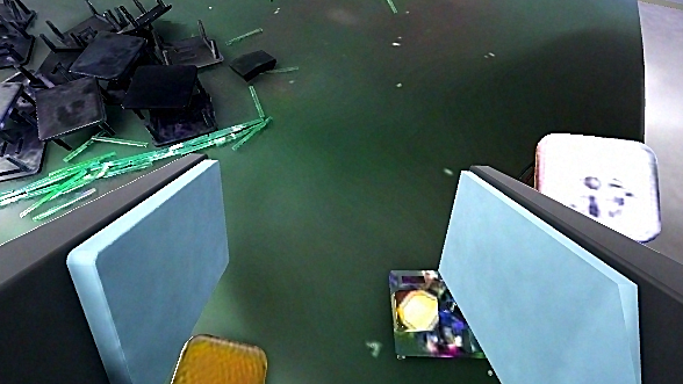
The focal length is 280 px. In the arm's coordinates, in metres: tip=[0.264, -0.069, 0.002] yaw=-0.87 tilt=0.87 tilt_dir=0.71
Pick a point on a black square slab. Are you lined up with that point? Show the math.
Black square slab: at (152, 86)
Where the gripper would land, going straight down: (327, 283)
Offset right in the picture ~ -0.124 m
Offset up in the picture ~ 0.121 m
Picture right, in the arm's axes = (cos(yaw), sin(yaw)) = (cos(-0.87), sin(-0.87)) = (0.645, -0.764)
Picture up, in the arm's axes = (-sin(yaw), cos(yaw)) = (0.764, 0.645)
Move = offset right * picture right + offset up * picture up = -0.124 * (0.645, -0.764) + 0.121 * (0.764, 0.645) = (0.012, 0.173) m
Goal = tip + move = (0.264, -0.069) + (0.012, 0.173) = (0.276, 0.104) m
Distance to move = sqrt(0.012**2 + 0.173**2) = 0.173 m
Lined up (within 0.02 m)? 0.173 >= 0.02, so no
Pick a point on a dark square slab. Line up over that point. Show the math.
Dark square slab: at (191, 53)
Where the gripper would land, going straight down: (327, 283)
Offset right in the picture ~ -0.117 m
Offset up in the picture ~ 0.173 m
Picture right, in the arm's axes = (cos(yaw), sin(yaw)) = (cos(-0.87), sin(-0.87)) = (0.645, -0.764)
Picture up, in the arm's axes = (-sin(yaw), cos(yaw)) = (0.764, 0.645)
Move = offset right * picture right + offset up * picture up = -0.117 * (0.645, -0.764) + 0.173 * (0.764, 0.645) = (0.057, 0.201) m
Goal = tip + move = (0.264, -0.069) + (0.057, 0.201) = (0.321, 0.132) m
Distance to move = sqrt(0.057**2 + 0.201**2) = 0.209 m
Lined up already (within 0.02 m)? 0.209 >= 0.02, so no
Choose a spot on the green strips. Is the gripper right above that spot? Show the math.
Green strips: at (51, 178)
Where the gripper would land, going straight down: (327, 283)
Offset right in the picture ~ -0.177 m
Offset up in the picture ~ 0.057 m
Picture right, in the arm's axes = (cos(yaw), sin(yaw)) = (cos(-0.87), sin(-0.87)) = (0.645, -0.764)
Picture up, in the arm's axes = (-sin(yaw), cos(yaw)) = (0.764, 0.645)
Move = offset right * picture right + offset up * picture up = -0.177 * (0.645, -0.764) + 0.057 * (0.764, 0.645) = (-0.071, 0.172) m
Goal = tip + move = (0.264, -0.069) + (-0.071, 0.172) = (0.193, 0.103) m
Distance to move = sqrt((-0.071)**2 + 0.172**2) = 0.186 m
Lined up (within 0.02 m)? 0.186 >= 0.02, so no
